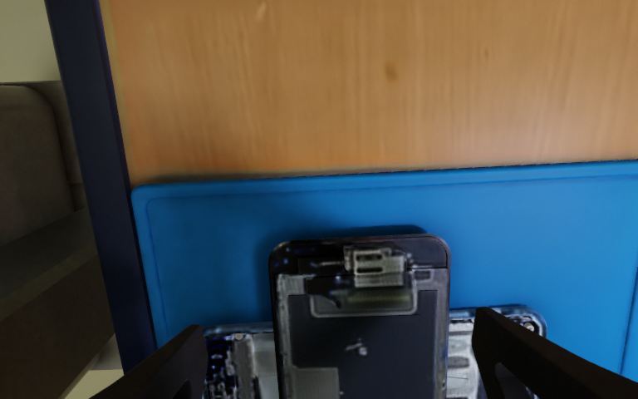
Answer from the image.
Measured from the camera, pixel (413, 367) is six inches away.
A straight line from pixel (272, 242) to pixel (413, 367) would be three inches long.
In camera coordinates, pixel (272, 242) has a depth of six inches.
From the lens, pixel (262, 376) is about six inches away.
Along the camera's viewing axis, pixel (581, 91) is five inches out.
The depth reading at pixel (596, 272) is six inches.
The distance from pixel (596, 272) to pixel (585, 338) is one inch.
